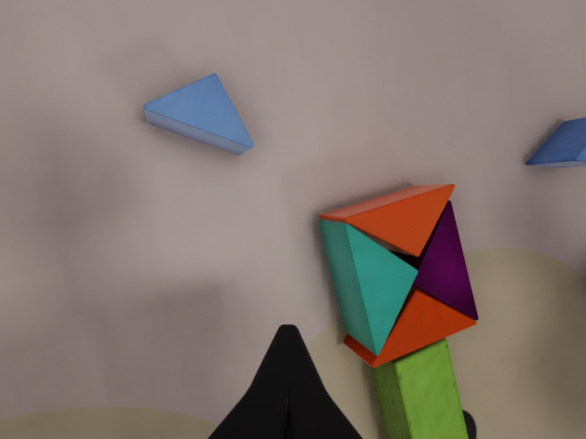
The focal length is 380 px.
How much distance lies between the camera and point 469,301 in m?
0.17

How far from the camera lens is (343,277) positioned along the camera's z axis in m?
0.16

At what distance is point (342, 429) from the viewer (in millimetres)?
62

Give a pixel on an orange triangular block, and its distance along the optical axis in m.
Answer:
(411, 210), 0.155 m

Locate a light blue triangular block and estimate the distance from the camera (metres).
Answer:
(194,105), 0.127 metres

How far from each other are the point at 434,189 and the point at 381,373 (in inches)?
3.35

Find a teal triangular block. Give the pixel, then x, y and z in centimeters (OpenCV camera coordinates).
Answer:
(373, 292), at (3.2, 2.9, 15.0)

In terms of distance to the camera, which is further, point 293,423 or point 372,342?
point 372,342

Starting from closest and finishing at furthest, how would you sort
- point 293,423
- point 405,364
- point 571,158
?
point 293,423, point 405,364, point 571,158

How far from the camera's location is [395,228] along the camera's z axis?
15.3 cm

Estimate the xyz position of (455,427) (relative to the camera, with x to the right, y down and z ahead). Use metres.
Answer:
(0.071, 0.091, 0.168)

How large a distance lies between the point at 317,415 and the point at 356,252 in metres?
0.09

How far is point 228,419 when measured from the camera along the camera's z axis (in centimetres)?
6.4

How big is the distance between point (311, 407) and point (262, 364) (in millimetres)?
18

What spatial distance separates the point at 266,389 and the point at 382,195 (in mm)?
125

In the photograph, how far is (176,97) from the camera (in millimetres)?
125

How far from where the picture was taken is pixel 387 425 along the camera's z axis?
18.2 centimetres

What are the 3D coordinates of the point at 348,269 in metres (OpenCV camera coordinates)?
(0.023, 0.020, 0.154)

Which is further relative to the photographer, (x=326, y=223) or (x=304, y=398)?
(x=326, y=223)

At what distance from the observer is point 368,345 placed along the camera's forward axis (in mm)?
157
